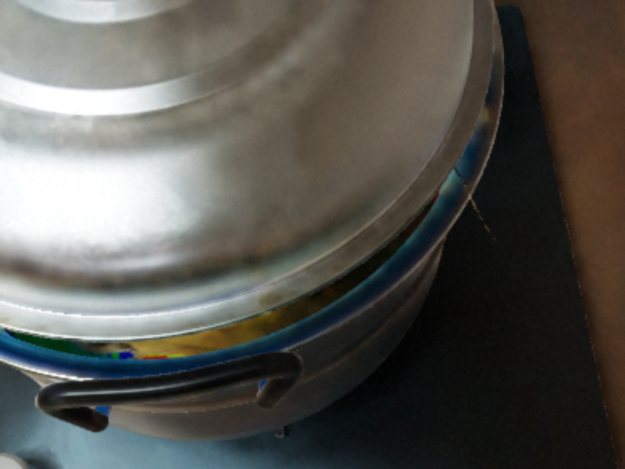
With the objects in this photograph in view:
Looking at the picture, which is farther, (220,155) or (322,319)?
(322,319)

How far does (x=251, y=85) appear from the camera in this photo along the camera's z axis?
307 millimetres

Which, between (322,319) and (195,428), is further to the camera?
(195,428)

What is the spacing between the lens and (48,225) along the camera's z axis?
0.30m

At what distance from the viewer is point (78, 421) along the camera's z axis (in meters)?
0.32

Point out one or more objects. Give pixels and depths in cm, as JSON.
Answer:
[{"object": "steel steamer pot", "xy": [326, 366], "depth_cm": 41.7}]

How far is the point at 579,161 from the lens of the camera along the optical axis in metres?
0.64

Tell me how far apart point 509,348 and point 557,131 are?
0.17m

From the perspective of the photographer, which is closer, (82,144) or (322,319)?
(82,144)

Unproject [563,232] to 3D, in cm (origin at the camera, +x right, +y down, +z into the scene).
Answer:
(16.4, -0.2, 60.9)

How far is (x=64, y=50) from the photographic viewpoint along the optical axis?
0.31 meters

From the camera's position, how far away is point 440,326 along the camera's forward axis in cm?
58.7

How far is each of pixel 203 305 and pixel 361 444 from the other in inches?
10.56

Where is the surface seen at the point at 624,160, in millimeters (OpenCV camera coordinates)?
(212, -50, 637)

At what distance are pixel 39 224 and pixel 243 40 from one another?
0.09m

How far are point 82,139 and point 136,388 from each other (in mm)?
81

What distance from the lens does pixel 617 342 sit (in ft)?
1.92

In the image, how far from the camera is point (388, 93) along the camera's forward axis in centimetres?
31.8
